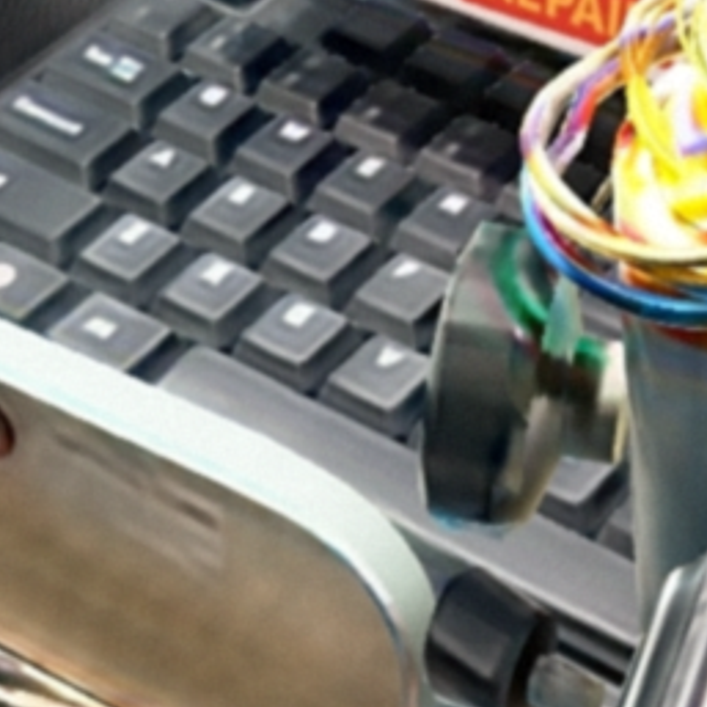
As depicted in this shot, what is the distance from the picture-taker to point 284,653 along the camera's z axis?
0.427 meters

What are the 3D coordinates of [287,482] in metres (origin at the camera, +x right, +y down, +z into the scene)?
(-0.009, 0.019, 0.389)

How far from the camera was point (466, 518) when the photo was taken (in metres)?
0.301

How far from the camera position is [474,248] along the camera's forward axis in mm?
301

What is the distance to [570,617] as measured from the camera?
41.1 cm

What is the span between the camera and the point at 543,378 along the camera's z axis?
11.66 inches

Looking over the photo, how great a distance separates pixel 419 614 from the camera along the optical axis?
38.9 centimetres

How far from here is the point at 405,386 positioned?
1.474 feet

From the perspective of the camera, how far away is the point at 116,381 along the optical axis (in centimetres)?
41.0

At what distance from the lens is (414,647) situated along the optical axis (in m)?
0.388
